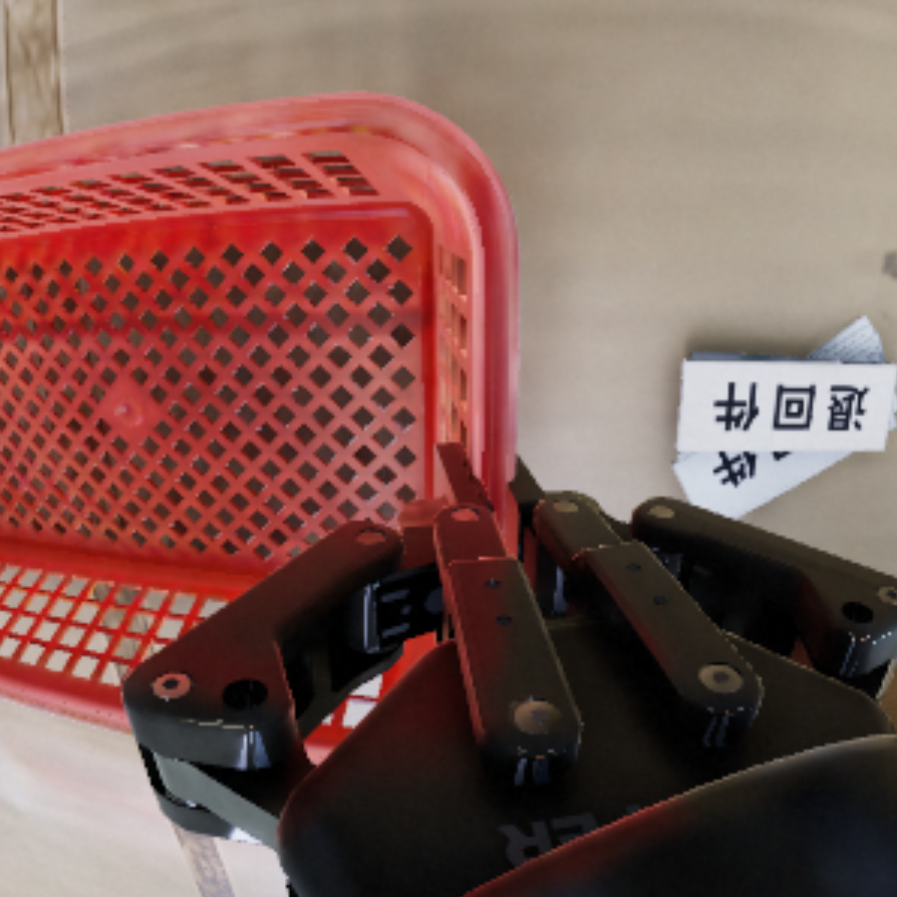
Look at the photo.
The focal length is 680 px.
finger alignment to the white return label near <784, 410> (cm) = right by 11; up by 1
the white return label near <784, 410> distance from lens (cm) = 19
